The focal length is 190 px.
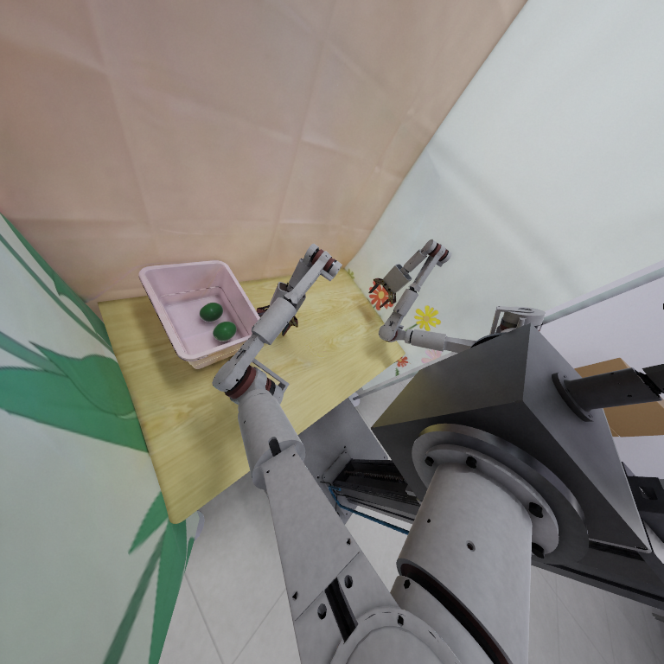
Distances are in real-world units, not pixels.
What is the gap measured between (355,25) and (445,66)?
0.309 m

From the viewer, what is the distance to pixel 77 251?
403 mm

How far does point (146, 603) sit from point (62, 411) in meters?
0.266

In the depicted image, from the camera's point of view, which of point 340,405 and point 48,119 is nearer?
point 48,119

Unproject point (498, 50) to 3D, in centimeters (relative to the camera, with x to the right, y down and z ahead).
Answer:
(45.0, -76.0, 52.4)

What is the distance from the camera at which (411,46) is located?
1.405 ft

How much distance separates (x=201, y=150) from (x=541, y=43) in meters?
0.852

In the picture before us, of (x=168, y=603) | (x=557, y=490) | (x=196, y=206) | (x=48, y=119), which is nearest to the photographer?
(x=557, y=490)

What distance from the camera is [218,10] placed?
265mm

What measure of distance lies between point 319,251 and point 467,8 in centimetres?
60.6

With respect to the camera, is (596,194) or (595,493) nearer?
(595,493)

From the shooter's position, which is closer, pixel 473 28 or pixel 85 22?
pixel 85 22

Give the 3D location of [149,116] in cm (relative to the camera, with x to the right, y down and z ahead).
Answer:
(-28.8, -33.9, 30.5)

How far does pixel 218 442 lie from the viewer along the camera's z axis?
1.643 ft

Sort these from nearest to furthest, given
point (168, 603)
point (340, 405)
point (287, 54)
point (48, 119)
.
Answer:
point (48, 119) < point (168, 603) < point (287, 54) < point (340, 405)

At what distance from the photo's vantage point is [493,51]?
530 mm

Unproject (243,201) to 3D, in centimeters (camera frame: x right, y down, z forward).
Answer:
(-23.1, -33.9, 50.6)

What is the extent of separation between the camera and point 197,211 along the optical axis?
0.465 meters

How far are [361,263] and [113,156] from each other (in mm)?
896

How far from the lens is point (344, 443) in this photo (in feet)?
3.287

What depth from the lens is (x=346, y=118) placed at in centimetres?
48.3

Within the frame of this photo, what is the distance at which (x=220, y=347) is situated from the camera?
0.480 meters

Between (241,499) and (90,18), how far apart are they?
1.480m
